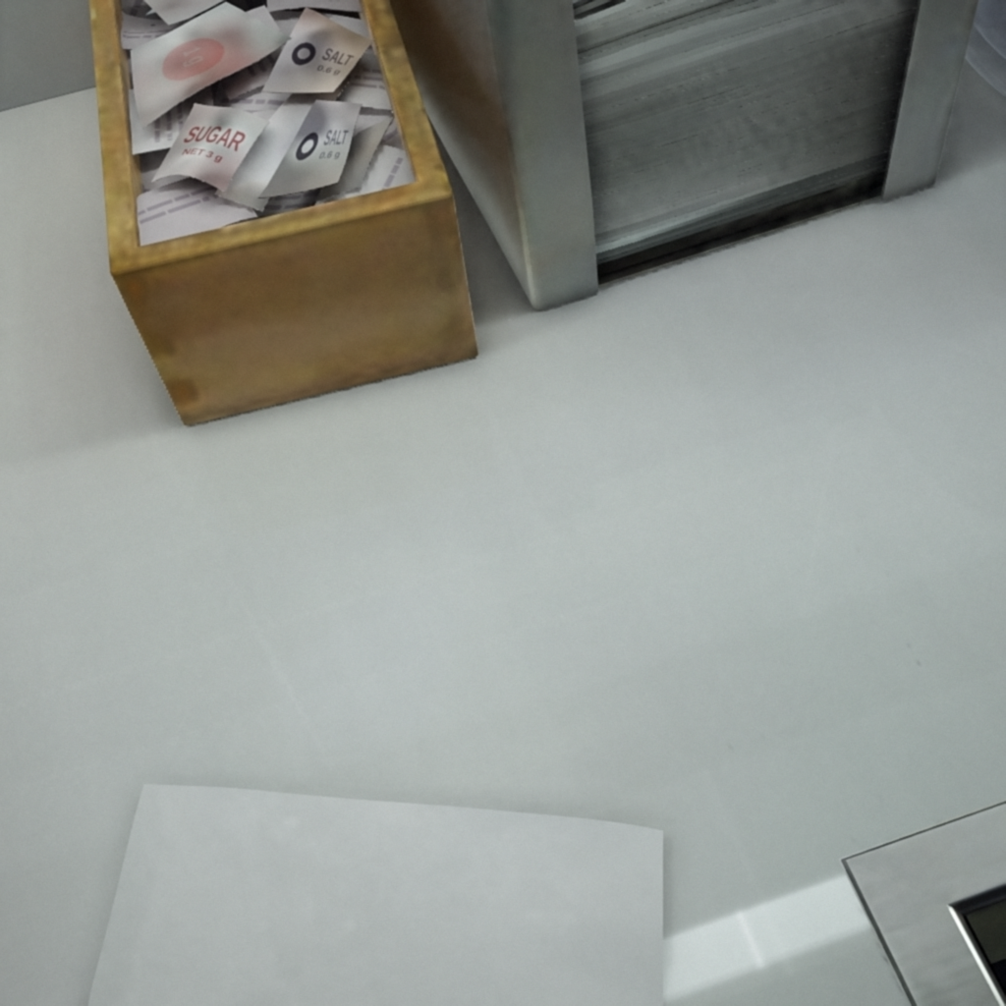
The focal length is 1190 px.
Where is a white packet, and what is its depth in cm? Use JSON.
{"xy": [210, 46], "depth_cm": 34.7}
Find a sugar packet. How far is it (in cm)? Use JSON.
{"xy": [207, 155], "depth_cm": 31.6}
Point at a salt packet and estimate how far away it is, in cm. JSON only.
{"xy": [321, 163], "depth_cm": 31.2}
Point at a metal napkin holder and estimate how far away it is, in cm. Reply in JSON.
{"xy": [523, 181], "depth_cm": 32.0}
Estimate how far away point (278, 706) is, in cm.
29.3
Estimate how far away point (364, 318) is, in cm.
33.1
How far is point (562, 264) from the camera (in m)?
0.349
